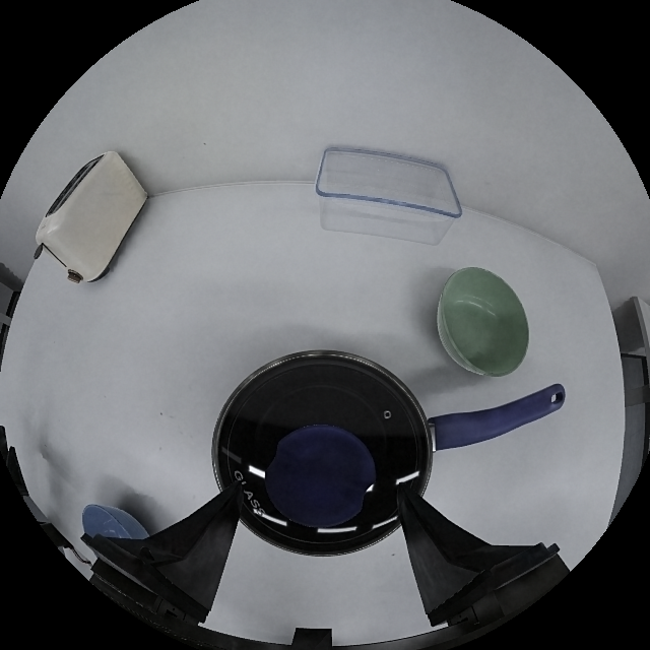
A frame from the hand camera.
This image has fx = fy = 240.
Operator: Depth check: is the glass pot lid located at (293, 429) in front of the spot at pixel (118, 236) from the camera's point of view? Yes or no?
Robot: yes
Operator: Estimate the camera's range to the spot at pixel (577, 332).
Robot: The depth is 11.1 inches.
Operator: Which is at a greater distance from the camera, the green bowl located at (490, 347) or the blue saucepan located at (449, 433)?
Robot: It's the green bowl.
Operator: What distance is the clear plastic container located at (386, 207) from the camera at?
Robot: Maybe 10.4 inches.
